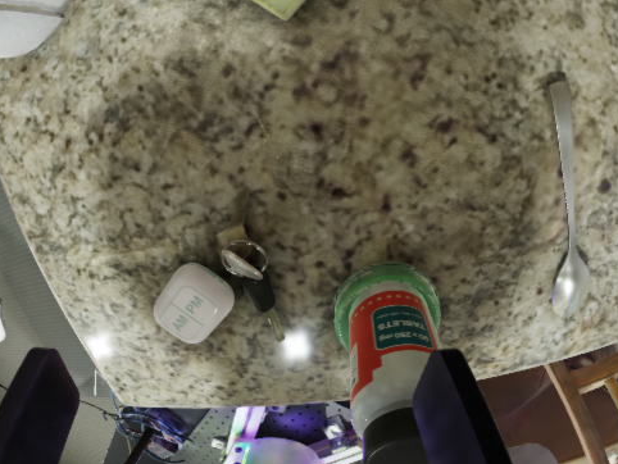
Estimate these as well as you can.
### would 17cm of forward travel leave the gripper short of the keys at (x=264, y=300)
nope

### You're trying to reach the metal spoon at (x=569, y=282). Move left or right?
right

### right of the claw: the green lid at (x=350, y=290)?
yep

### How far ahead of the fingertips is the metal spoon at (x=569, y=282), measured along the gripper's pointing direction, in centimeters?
8.3cm

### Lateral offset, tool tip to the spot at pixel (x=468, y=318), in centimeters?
right by 14.9cm

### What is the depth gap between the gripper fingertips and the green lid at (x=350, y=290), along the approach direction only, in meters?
0.108m

